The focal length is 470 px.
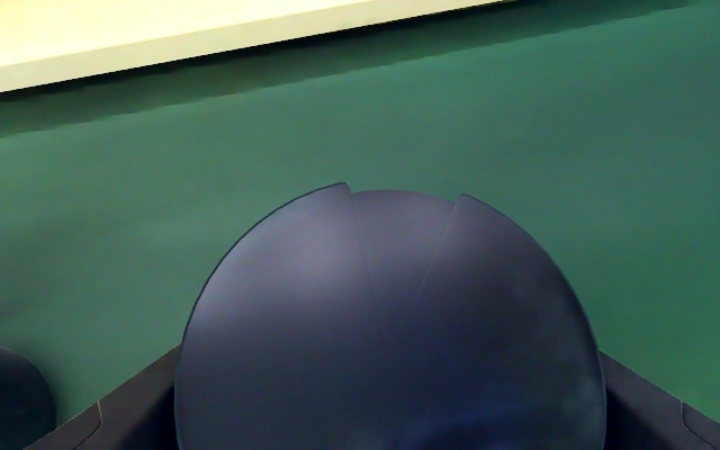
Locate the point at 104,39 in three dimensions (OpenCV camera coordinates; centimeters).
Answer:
(-11.9, -8.6, 21.6)

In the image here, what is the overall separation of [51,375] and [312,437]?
169 mm

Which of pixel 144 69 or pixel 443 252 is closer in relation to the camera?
pixel 443 252

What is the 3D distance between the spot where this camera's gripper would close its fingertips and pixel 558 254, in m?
0.133

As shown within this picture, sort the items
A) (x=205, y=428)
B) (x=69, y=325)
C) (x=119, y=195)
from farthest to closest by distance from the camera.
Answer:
(x=119, y=195)
(x=69, y=325)
(x=205, y=428)

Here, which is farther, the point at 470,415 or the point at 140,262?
the point at 140,262

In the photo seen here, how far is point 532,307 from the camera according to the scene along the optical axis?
0.086 meters

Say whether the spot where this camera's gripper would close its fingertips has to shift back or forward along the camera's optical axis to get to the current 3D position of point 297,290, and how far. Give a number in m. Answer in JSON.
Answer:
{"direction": "back", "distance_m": 0.029}

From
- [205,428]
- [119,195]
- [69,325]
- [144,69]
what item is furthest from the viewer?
[144,69]

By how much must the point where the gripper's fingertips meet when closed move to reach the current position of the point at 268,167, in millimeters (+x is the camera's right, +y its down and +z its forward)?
(-49, -58, 115)

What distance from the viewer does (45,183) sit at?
22.7cm

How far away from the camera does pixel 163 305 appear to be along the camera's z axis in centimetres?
20.5

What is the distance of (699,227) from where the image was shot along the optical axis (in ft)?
0.720

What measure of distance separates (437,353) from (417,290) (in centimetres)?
1.2

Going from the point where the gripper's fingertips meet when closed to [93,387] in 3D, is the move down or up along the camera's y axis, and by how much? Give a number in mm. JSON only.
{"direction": "down", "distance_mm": 38}

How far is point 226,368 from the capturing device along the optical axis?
82 mm

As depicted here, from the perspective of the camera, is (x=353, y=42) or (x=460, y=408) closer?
(x=460, y=408)

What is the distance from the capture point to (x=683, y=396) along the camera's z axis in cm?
19.1

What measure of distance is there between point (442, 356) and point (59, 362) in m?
0.184

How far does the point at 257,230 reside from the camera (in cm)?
9.2

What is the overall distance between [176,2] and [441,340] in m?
0.217

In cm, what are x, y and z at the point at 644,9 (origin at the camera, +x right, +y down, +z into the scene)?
(16.6, -12.6, 27.2)

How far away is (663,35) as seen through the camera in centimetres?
26.5

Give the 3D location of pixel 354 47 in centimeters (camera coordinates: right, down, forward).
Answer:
(-0.3, -9.9, 26.0)

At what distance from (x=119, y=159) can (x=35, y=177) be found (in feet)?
0.134

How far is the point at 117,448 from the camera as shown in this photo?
2.77 inches

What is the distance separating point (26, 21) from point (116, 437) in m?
0.230
